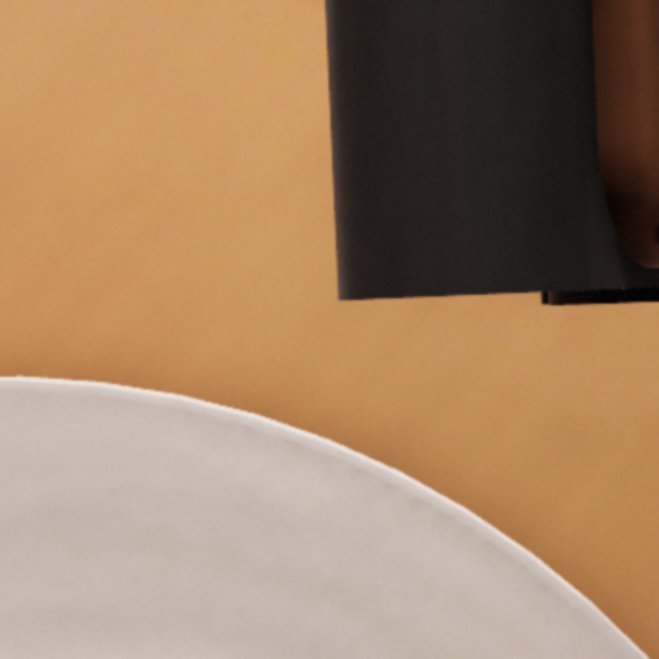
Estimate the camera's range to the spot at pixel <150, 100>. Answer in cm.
Roughly 17.3 centimeters.
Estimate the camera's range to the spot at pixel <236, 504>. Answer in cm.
Roughly 14.3 centimeters.
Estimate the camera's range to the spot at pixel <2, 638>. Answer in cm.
Roughly 15.5 centimeters.
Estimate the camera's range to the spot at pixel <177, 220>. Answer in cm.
Roughly 17.2 centimeters.
